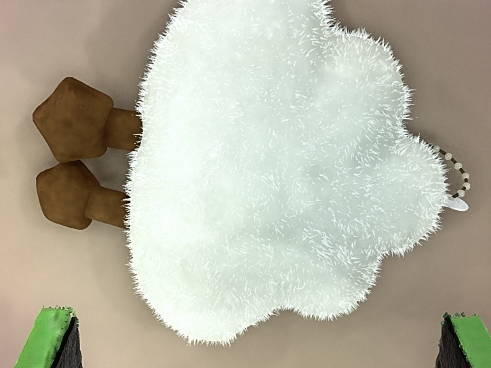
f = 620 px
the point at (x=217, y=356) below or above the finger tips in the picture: below
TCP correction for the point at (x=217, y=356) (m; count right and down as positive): -0.012, 0.049
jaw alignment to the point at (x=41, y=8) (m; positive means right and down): -0.058, -0.070
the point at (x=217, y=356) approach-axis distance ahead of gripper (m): 0.038
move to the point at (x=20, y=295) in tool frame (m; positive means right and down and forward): -0.078, 0.023, 0.039
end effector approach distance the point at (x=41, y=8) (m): 0.038
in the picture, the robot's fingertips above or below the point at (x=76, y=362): above
